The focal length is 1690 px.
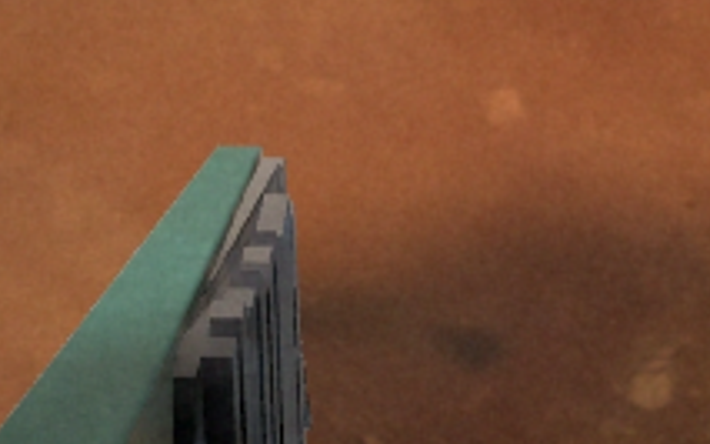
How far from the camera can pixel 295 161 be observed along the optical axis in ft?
1.469

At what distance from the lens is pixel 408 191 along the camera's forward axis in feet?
1.469

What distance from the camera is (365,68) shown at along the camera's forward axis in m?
0.438

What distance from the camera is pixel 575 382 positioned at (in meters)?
0.462

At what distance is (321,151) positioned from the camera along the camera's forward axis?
0.446 meters

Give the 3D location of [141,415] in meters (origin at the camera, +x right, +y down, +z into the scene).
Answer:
(-0.012, 0.011, 0.097)

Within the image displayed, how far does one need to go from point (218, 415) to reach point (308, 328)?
1.164 ft

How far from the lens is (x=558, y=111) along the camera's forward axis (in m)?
0.437

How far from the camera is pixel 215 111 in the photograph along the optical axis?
0.445 metres

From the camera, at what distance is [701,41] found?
16.85 inches

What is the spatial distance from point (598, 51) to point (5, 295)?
173 millimetres

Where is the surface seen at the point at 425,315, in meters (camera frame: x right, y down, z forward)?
(0.019, 0.025, 0.459)

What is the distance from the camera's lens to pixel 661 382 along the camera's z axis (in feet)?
1.508

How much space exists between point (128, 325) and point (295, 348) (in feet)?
0.101

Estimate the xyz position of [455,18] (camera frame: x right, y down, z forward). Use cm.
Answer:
(2.6, -5.2, 43.1)
